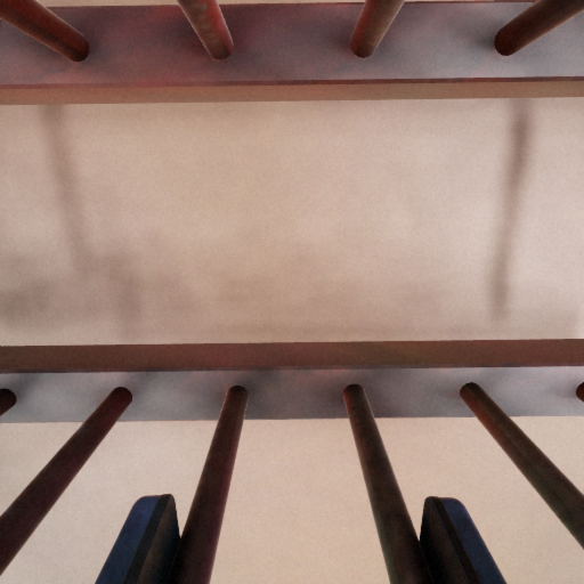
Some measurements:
Query: Give me the depth of the brown dish rack at (241,390). In inches, please. Tell me briefly.
Result: The estimated depth of the brown dish rack at (241,390) from the camera is 5.2 in.
Query: i need the depth for point (463,298)
In inches, please. Tell me briefly.
Result: Point (463,298) appears at a camera distance of 7.2 in.
Query: Which is closer to the camera if you compare point (69,0) and point (39,431)? Tell me briefly.
Result: Of point (69,0) and point (39,431), the camera is closer to point (69,0).
Query: Distance from camera: which is greater, point (392,395) or point (381,208)? Tell me briefly.
Result: Between point (381,208) and point (392,395), the one that lies farther from the camera is point (381,208).
Query: Does point (459,326) sit beyond the 5 in mark from the camera?
Result: yes
